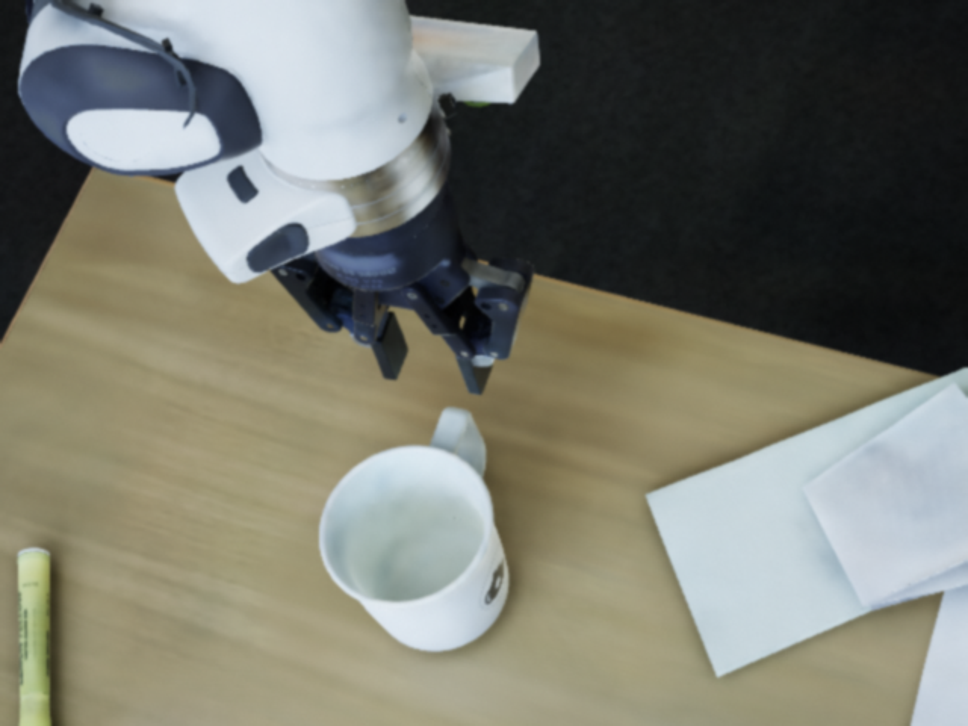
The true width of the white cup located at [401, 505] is 0.09 m.
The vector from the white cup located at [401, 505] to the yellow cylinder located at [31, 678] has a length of 0.23 m.
